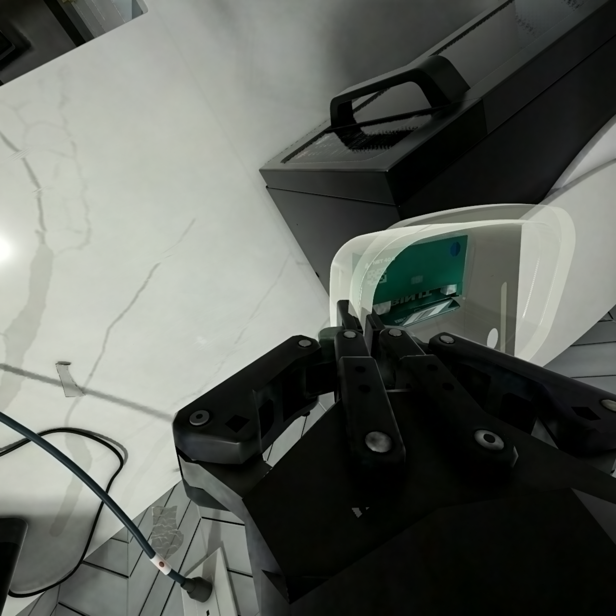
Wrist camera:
Out of the black cord near (16, 595) and the long blue-grey cable near (40, 442), the one further from the camera is the black cord.
Out of pixel (306, 31) and pixel (428, 457), the one further from the camera is pixel (306, 31).
Out of pixel (227, 414) and pixel (319, 195), the one further from the camera is pixel (319, 195).
Out of pixel (374, 46) and pixel (27, 1), the one further from the camera is pixel (27, 1).
The scene depth at pixel (296, 334) is 65.7 cm.
Pixel (27, 1) and the black cord near (16, 595) are 147.9 cm apart.
Between the long blue-grey cable near (40, 442) and pixel (374, 46), the distance is 76.4 cm.
